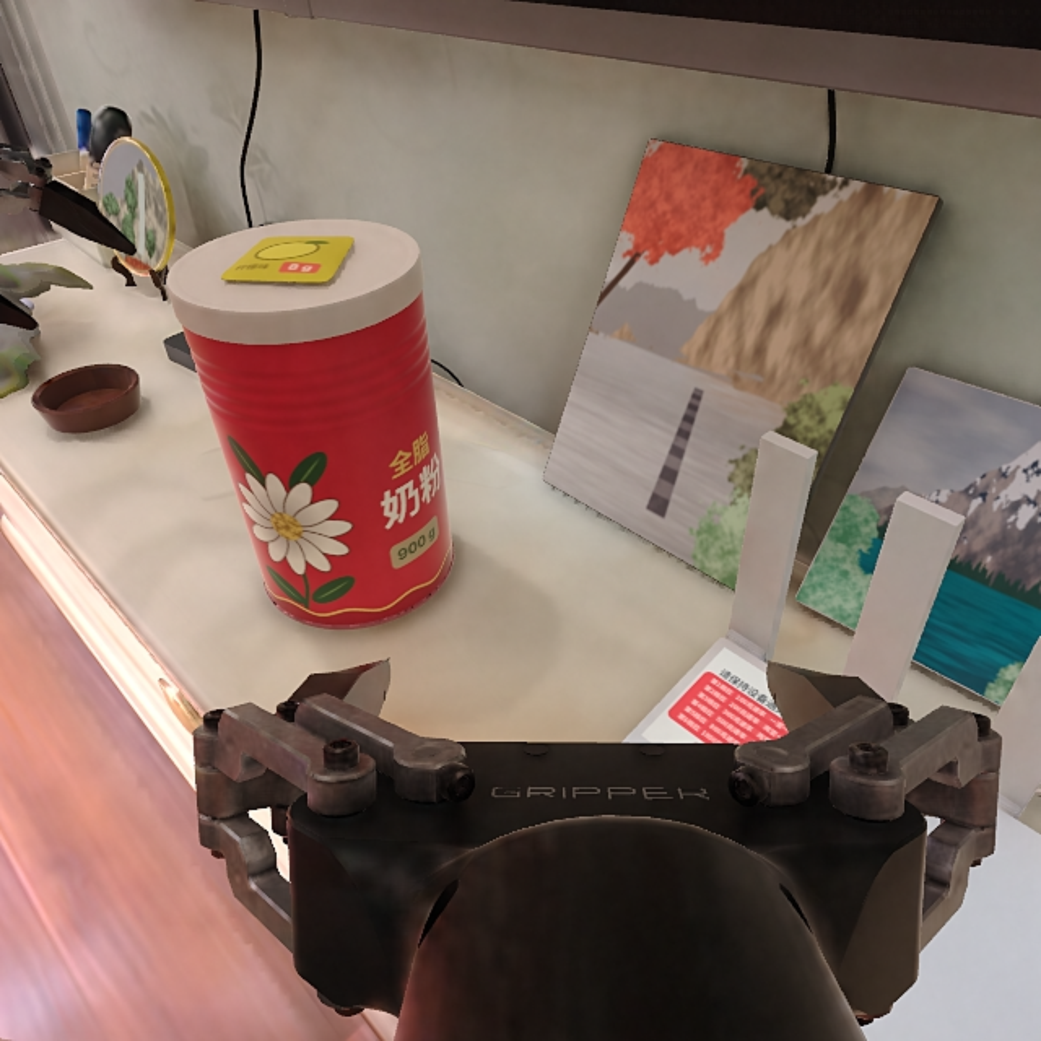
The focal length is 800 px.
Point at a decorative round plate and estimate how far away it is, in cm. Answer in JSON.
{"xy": [150, 205], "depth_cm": 87.5}
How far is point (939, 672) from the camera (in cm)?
45.3
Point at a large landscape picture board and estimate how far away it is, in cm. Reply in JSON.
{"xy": [714, 291], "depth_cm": 50.7}
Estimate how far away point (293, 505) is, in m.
0.443
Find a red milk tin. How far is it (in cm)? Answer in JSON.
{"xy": [383, 534], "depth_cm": 46.7}
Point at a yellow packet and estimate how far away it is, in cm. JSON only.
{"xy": [265, 262], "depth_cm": 40.8}
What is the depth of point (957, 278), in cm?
44.1
